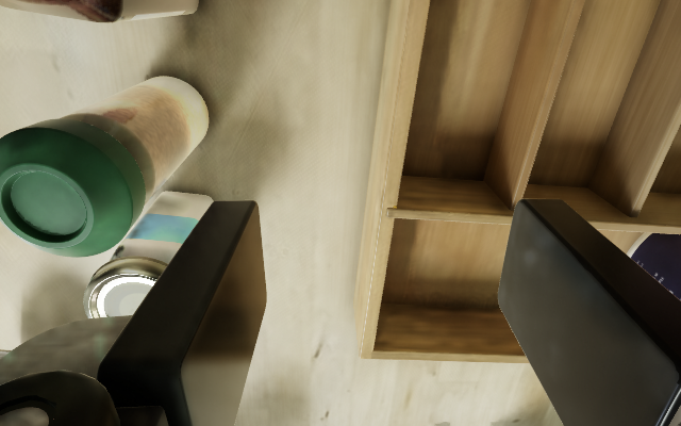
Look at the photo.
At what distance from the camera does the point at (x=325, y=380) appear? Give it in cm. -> 32.3 centimetres.
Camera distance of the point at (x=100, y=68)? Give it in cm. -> 21.4 centimetres.
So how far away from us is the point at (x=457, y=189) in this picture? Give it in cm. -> 22.8 centimetres.
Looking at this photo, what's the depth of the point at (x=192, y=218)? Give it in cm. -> 22.0 centimetres.
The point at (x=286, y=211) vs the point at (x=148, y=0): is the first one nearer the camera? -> No.
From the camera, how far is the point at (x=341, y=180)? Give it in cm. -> 24.8 centimetres.
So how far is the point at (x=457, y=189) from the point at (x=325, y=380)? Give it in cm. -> 18.9 centimetres.
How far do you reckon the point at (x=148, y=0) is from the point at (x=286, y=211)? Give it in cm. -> 13.9 centimetres.
